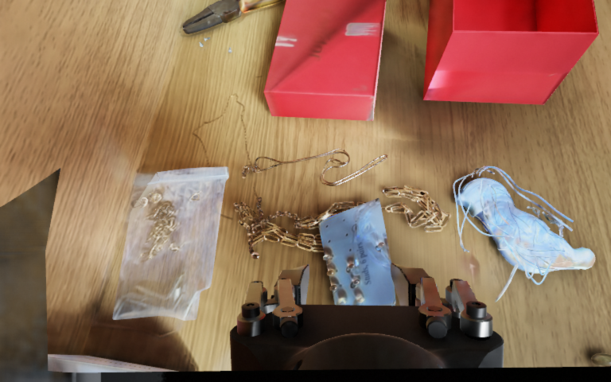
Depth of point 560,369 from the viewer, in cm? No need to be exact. Close to 2 cm.
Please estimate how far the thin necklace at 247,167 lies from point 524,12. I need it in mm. It's about 297 mm.
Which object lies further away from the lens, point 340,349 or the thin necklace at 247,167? I think the thin necklace at 247,167.
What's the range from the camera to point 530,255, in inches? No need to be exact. It's 10 in away.
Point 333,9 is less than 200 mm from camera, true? Nope.
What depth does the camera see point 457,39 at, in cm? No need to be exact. The camera is 26 cm from point 457,39.
